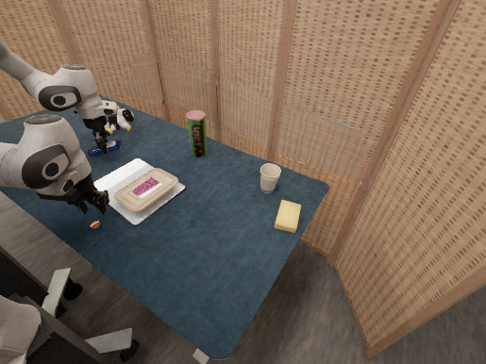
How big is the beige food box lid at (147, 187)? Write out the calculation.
True size ≈ 19.1 cm
Opposite edges: (123, 203), (170, 174)
Size in the image = sqrt((170 - 123)^2 + (203 - 174)^2) = 55 px
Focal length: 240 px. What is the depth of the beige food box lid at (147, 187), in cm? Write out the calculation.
Distance from the camera = focal length * true size / size in the image = 240 * 19.1 / 55 = 83.3 cm
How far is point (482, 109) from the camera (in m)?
0.609
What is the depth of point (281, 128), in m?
1.196
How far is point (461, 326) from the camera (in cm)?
127.0
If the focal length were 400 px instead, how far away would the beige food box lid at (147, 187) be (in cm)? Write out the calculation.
Distance from the camera = focal length * true size / size in the image = 400 * 19.1 / 55 = 138.9 cm
